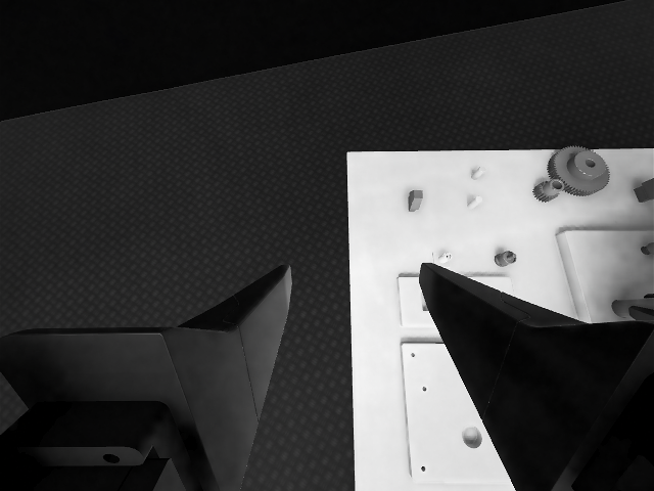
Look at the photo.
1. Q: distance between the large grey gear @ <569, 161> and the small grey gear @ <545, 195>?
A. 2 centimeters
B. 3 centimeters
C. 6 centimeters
C
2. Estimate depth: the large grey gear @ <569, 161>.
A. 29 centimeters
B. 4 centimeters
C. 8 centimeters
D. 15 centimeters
A
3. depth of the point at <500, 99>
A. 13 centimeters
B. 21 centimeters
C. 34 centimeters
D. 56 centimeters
C
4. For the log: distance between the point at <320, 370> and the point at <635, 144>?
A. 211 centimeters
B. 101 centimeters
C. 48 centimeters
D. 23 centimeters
C
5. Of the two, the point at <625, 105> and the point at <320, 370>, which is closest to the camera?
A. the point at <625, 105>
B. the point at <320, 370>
B
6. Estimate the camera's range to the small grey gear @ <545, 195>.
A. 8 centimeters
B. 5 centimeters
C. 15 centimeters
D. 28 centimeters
D
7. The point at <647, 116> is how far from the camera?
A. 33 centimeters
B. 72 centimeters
A
